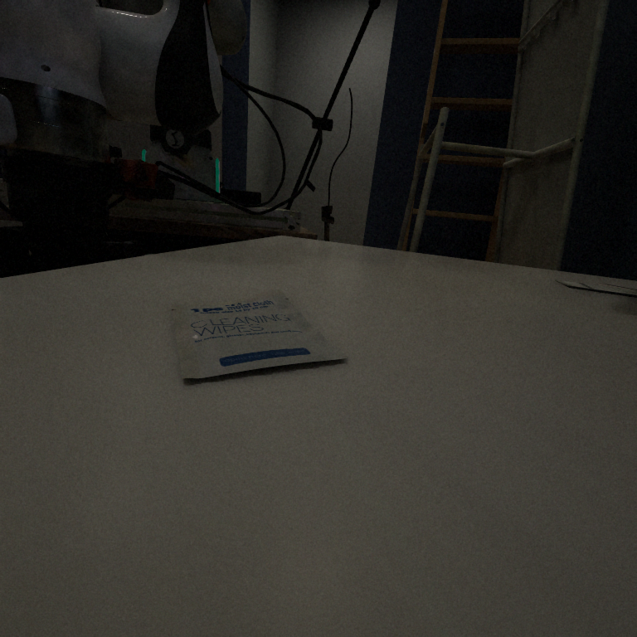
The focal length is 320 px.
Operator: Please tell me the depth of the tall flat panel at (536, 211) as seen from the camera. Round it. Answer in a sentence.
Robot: Along the camera's viewing axis, the tall flat panel at (536, 211) is 89cm out.
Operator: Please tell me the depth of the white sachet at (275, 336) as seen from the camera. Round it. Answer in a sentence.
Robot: Along the camera's viewing axis, the white sachet at (275, 336) is 13cm out.
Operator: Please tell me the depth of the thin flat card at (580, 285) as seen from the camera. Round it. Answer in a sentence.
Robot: Along the camera's viewing axis, the thin flat card at (580, 285) is 35cm out.
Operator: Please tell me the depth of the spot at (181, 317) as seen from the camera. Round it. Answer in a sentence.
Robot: Along the camera's viewing axis, the spot at (181, 317) is 14cm out.
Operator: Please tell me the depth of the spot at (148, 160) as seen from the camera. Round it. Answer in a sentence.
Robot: Along the camera's viewing axis, the spot at (148, 160) is 66cm out.
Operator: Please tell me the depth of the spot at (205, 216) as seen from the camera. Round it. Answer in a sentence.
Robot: Along the camera's viewing axis, the spot at (205, 216) is 66cm out.
